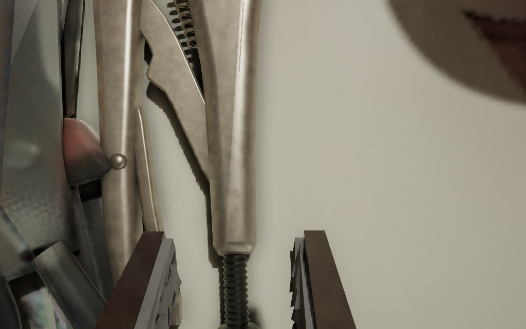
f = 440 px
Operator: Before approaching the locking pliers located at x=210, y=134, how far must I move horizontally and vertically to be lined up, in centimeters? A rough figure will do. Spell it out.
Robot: left by one centimetre, up by one centimetre
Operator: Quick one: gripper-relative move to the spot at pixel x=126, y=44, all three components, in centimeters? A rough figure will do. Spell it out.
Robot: left by four centimetres, up by three centimetres, forward by seven centimetres
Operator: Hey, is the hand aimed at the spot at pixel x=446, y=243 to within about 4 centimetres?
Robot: no
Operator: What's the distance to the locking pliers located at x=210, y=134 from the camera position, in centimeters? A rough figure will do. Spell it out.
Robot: fourteen centimetres
